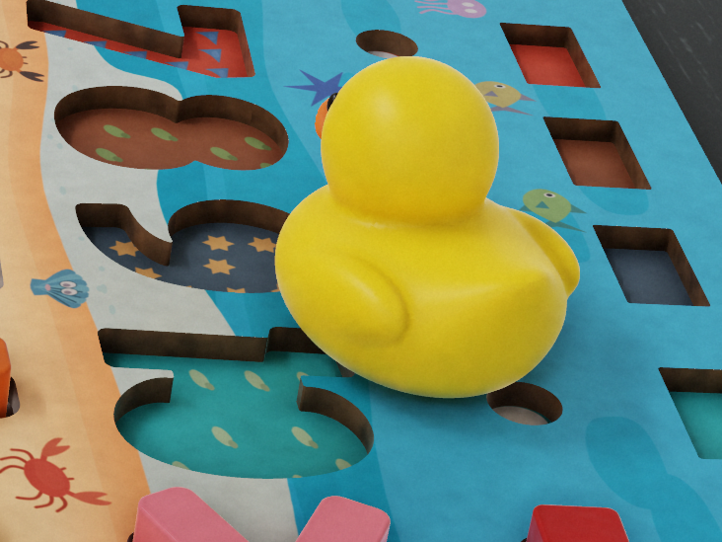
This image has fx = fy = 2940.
depth from camera for the yellow rubber duck at (397, 136)

0.433 metres

Is distance camera to the surface at (160, 434) smaller than 0.62 metres?

Yes

Ranking the surface at (176, 370) and the surface at (210, 10) by distance from the camera, which comes out farther?

The surface at (210, 10)

How far does the camera sit from the surface at (272, 158)?

0.511 metres

How far back from the lens is the surface at (618, 213)?

0.504 metres

